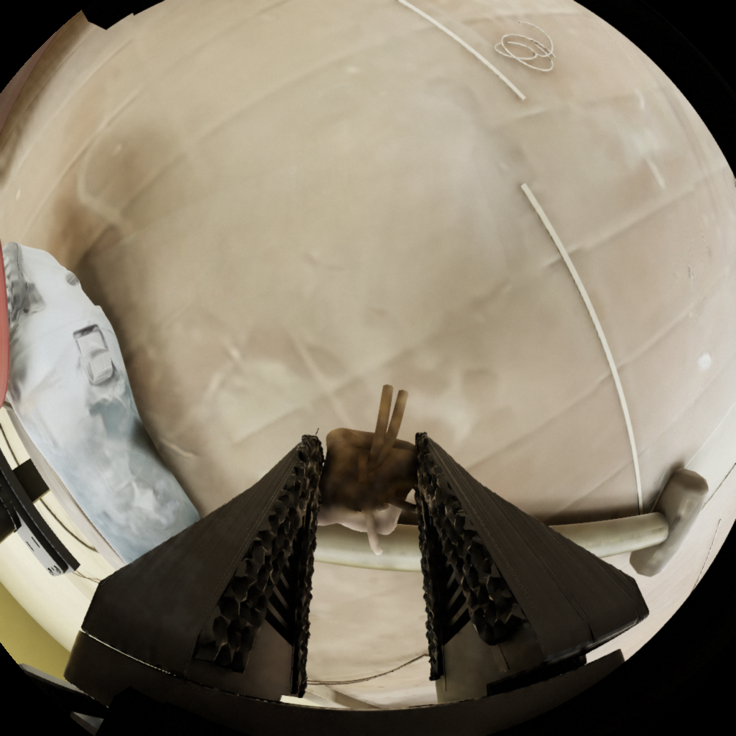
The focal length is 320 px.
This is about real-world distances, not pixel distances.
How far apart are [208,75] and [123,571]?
215 mm

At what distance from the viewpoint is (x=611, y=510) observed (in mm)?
175

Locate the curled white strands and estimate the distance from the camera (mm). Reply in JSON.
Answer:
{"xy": [510, 54], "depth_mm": 96}

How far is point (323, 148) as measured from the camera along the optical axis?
12.2 cm

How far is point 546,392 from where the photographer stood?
0.495 ft

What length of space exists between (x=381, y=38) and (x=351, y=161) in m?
0.085

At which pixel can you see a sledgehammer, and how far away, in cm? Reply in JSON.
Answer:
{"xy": [606, 537], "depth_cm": 14.8}

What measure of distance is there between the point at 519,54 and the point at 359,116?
0.109 metres

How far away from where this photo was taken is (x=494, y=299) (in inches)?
5.48

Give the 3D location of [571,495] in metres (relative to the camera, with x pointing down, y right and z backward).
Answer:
(0.085, 0.135, -0.169)

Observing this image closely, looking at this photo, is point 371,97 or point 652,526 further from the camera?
point 652,526

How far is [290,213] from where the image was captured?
0.428 ft

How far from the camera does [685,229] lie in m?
0.122

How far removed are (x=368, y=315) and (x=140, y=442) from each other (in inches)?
5.41

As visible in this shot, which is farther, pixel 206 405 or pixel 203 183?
pixel 206 405

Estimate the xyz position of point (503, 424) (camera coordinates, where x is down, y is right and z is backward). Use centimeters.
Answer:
(3.0, 7.2, -15.5)

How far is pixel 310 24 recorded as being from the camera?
0.325 ft

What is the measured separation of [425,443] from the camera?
8.7 cm

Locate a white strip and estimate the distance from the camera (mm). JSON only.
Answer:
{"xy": [611, 365], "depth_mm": 144}
